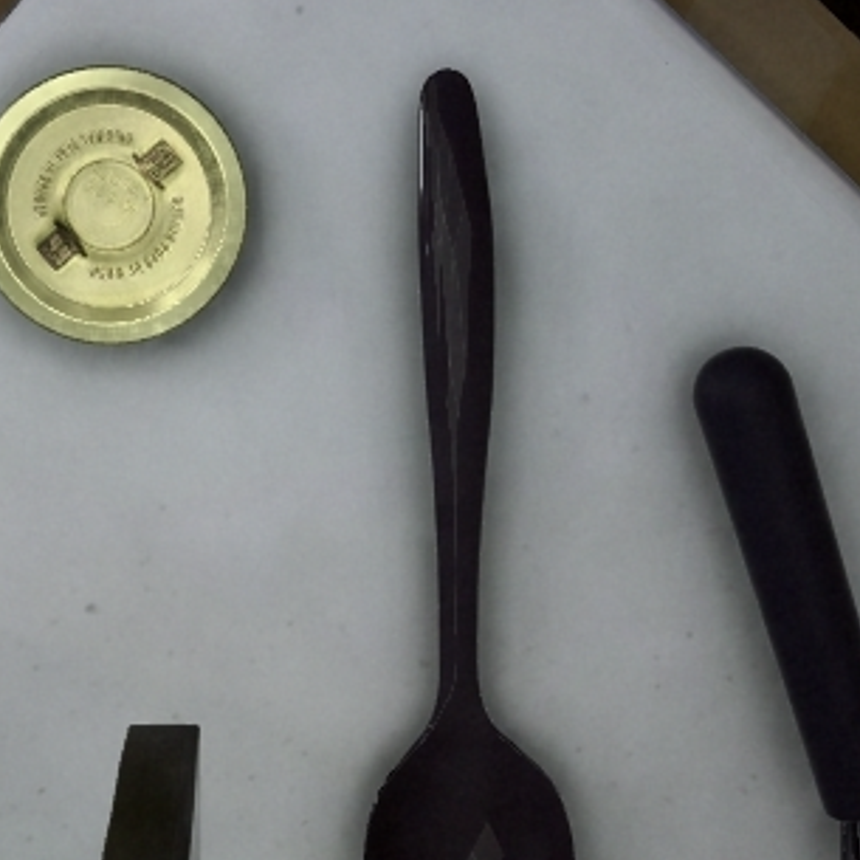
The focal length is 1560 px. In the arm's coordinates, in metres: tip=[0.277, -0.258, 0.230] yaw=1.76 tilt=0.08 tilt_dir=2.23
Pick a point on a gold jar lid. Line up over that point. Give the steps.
Gold jar lid: at (117, 173)
Spot straight below the gripper: (330, 405)
Gap right in the image ≈ -0.052 m
Gap up in the image ≈ 0.058 m
Image right, in the arm's axes = (cos(yaw), sin(yaw)) = (cos(1.76), sin(1.76)) = (-0.188, 0.982)
Image up, in the arm's axes = (-sin(yaw), cos(yaw)) = (-0.982, -0.188)
Move = gap right × image right + gap up × image up = -0.052 × (-0.188, 0.982) + 0.058 × (-0.982, -0.188) = (-0.047, -0.062) m
Target = tip + move = (0.277, -0.258) + (-0.047, -0.062) = (0.230, -0.320) m
Distance to move = √((-0.047)² + (-0.062)²) = 0.078 m
Lined up before the move (within 0.02 m)? 0.078 ≥ 0.02, so no
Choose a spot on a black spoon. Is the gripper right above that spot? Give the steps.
Black spoon: at (430, 847)
Spot straight below the gripper: (330, 405)
Gap right in the image ≈ 0.027 m
Gap up in the image ≈ -0.115 m
Image right, in the arm's axes = (cos(yaw), sin(yaw)) = (cos(1.76), sin(1.76)) = (-0.188, 0.982)
Image up, in the arm's axes = (-sin(yaw), cos(yaw)) = (-0.982, -0.188)
Move = gap right × image right + gap up × image up = 0.027 × (-0.188, 0.982) + (-0.115) × (-0.982, -0.188) = (0.108, 0.048) m
Target = tip + move = (0.277, -0.258) + (0.108, 0.048) = (0.385, -0.210) m
Distance to move = √(0.108² + 0.048²) = 0.118 m
Lined up (within 0.02 m)? 0.118 ≥ 0.02, so no
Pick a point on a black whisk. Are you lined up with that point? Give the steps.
Black whisk: at (838, 717)
Spot straight below the gripper: (330, 405)
Gap right in the image ≈ 0.123 m
Gap up in the image ≈ -0.074 m
Image right, in the arm's axes = (cos(yaw), sin(yaw)) = (cos(1.76), sin(1.76)) = (-0.188, 0.982)
Image up, in the arm's axes = (-sin(yaw), cos(yaw)) = (-0.982, -0.188)
Move = gap right × image right + gap up × image up = 0.123 × (-0.188, 0.982) + (-0.074) × (-0.982, -0.188) = (0.050, 0.135) m
Target = tip + move = (0.277, -0.258) + (0.050, 0.135) = (0.327, -0.123) m
Distance to move = √(0.050² + 0.135²) = 0.144 m
Lined up (within 0.02 m)? 0.144 ≥ 0.02, so no
